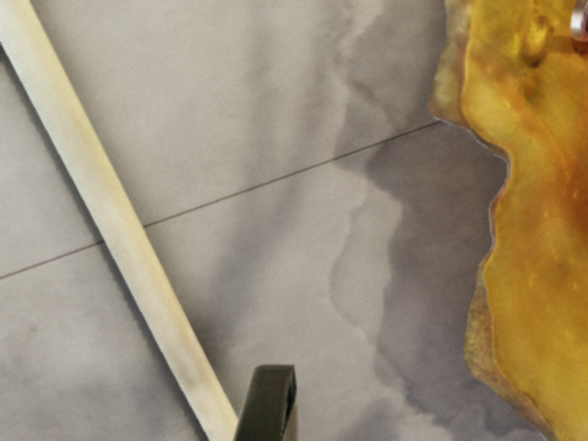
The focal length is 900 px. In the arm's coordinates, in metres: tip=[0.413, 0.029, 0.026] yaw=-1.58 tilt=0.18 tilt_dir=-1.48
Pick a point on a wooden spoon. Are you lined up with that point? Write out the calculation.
Wooden spoon: pixel (63, 102)
Spot straight below the gripper: (392, 219)
Error right in the image ~ -0.093 m
Error up in the image ~ 0.037 m
Image right, in the arm's axes = (cos(yaw), sin(yaw)) = (cos(-1.58), sin(-1.58)) = (-0.009, -1.000)
Image up, in the arm's axes = (-sin(yaw), cos(yaw)) = (1.000, -0.009)
Move = error right * image right + error up * image up = -0.093 * (-0.009, -1.000) + 0.037 * (1.000, -0.009) = (0.038, 0.093) m
New position = tip + move = (0.413, 0.029) + (0.038, 0.093) = (0.451, 0.122) m
Length of the move = sqrt(0.038**2 + 0.093**2) = 0.100 m
Lined up (within 0.02 m)? 0.100 >= 0.02, so no
